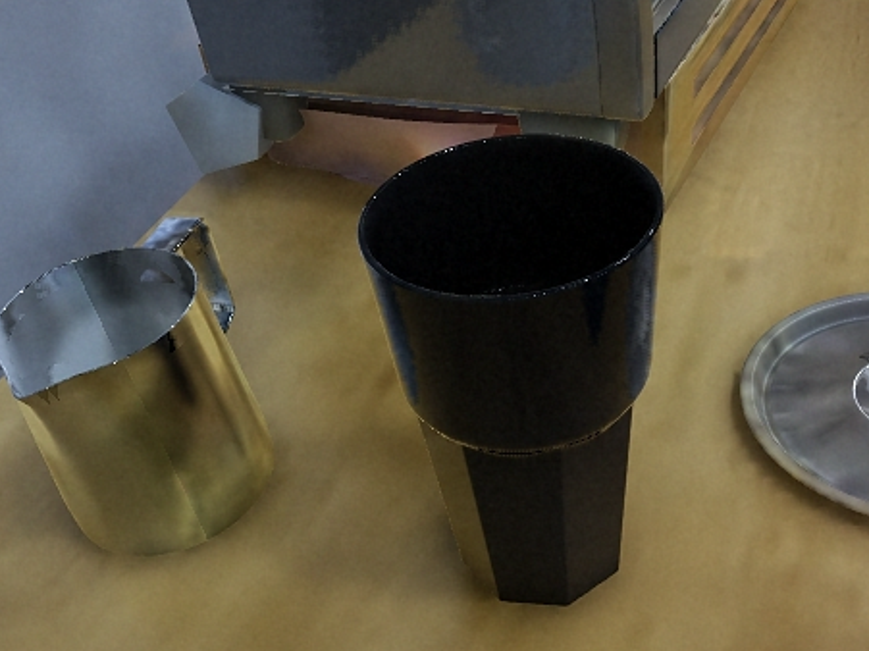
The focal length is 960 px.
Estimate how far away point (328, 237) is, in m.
0.481
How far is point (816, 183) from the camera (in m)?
0.453
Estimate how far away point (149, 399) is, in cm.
30.1
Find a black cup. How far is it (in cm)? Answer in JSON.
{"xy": [561, 326], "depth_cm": 21.4}
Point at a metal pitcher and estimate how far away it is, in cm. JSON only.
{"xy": [101, 386], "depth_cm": 29.2}
